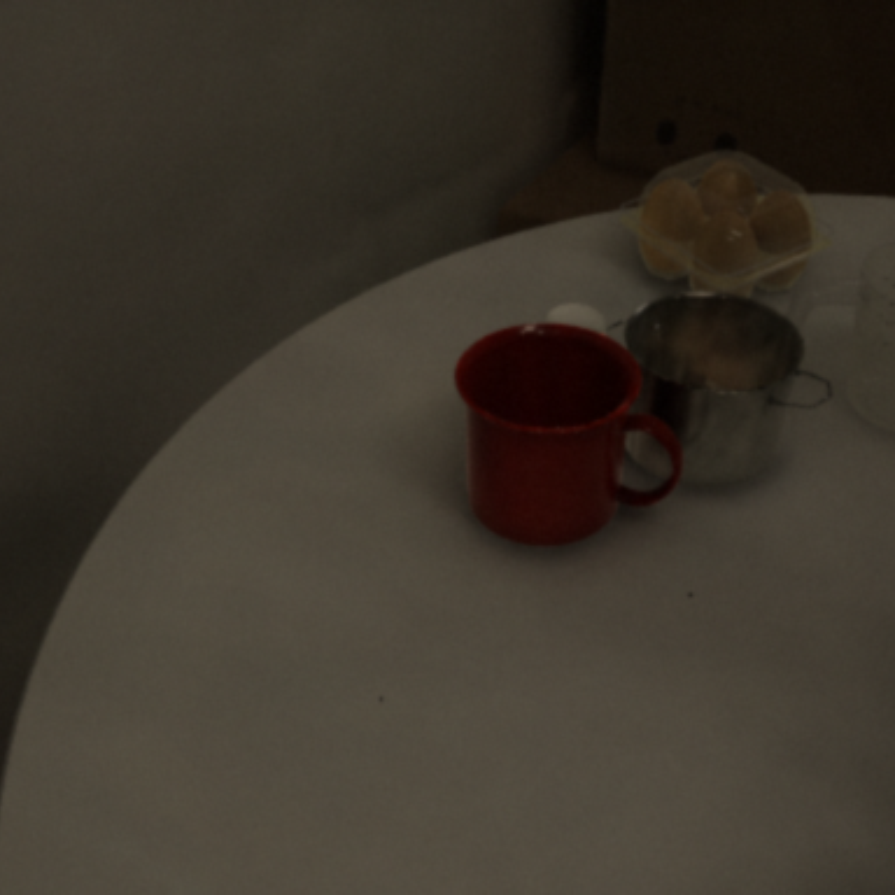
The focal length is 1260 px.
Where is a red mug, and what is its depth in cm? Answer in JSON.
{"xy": [544, 439], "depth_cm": 58.6}
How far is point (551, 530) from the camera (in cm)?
62.3
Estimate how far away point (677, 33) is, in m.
1.28
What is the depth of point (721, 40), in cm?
126.8
